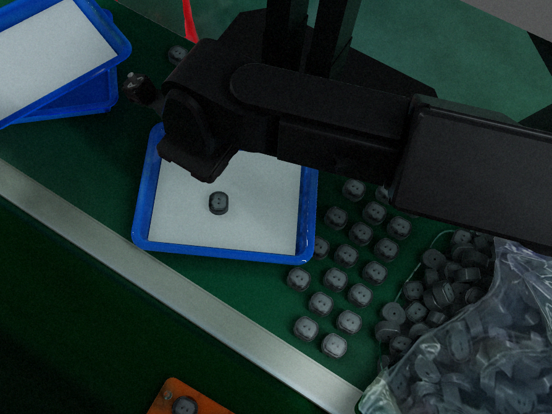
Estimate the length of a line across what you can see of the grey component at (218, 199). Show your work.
True size ≈ 3.0 cm
Endpoints: (218, 191), (218, 214)
Size in pixels = 214 - 191 = 23 px
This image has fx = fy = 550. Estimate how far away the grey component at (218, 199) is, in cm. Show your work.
Distance = focal length * true size / size in pixels = 550 * 3.0 / 23 = 71.7 cm
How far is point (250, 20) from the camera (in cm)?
145.8
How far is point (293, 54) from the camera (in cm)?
107.9
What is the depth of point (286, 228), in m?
0.68
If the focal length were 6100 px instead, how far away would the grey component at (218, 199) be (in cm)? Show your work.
Distance = focal length * true size / size in pixels = 6100 * 3.0 / 23 = 795.7 cm
